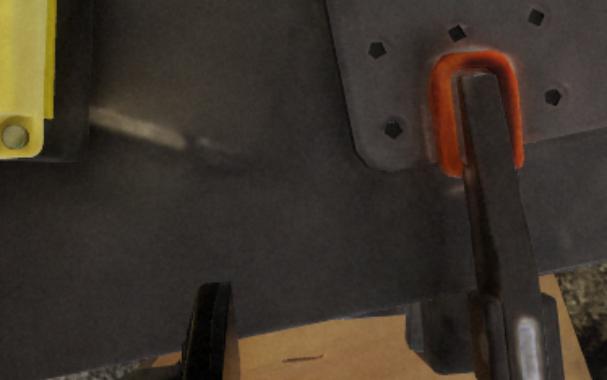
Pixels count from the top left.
Input: How far from the camera would you say the surface at 106,379 is?
Options: 215.7 cm | 99.5 cm | 45.9 cm
Output: 99.5 cm
Input: Please give distance of the surface at 172,215 from the clamp at 505,356.
Options: 19.6 cm | 34.5 cm | 6.3 cm | 11.2 cm
Output: 11.2 cm
Input: Let me know the depth of the clamp at 505,356.
Options: 12.5 cm | 37.5 cm | 21.6 cm | 65.1 cm
Output: 21.6 cm
Input: Please report the distance between the lens and the surface at 338,85.
Options: 81.0 cm | 45.8 cm | 25.8 cm
Output: 25.8 cm
Input: please estimate depth for the surface at 172,215
Options: 7.5 cm | 13.9 cm | 25.8 cm
Output: 25.8 cm
Input: Need depth of the surface at 263,39 from the camera.
Options: 25.8 cm | 38.7 cm
Output: 25.8 cm
Input: How much is the distance from the surface at 305,133 to the surface at 106,379?
Options: 51.2 cm | 81.5 cm
Output: 81.5 cm
